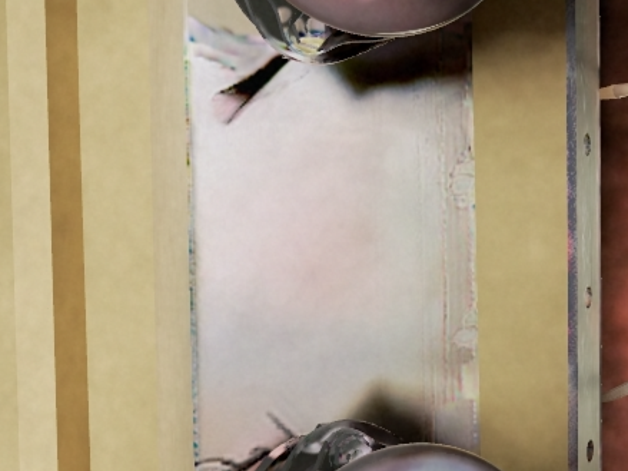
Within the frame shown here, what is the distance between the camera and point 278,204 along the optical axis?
567 mm

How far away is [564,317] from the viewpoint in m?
0.571

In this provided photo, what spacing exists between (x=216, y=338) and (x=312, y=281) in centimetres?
6.3

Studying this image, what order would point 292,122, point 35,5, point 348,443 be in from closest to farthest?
point 348,443 < point 292,122 < point 35,5

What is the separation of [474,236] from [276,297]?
0.122m

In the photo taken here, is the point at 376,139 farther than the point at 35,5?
No

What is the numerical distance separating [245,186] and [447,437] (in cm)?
18.8

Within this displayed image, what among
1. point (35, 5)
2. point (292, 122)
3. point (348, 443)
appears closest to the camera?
point (348, 443)

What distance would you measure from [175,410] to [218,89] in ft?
0.657

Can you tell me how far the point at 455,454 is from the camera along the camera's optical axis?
0.448 metres

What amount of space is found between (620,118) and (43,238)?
0.475 metres

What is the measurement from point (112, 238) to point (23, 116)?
10.7cm

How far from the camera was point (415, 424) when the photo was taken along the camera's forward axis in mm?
586

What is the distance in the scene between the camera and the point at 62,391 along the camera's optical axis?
27.93 inches

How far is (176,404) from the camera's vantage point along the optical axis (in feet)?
2.005

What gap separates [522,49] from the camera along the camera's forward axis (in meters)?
0.580

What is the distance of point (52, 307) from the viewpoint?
70.4 centimetres

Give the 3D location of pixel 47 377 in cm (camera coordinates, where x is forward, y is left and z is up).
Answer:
(70.6, 18.9, -10.1)

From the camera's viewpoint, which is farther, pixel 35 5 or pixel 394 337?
pixel 35 5

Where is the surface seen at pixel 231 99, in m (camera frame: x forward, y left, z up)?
(0.560, 0.046, 0.075)

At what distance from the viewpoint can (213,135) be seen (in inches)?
21.97

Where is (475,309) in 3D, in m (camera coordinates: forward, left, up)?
(0.594, -0.095, -0.044)
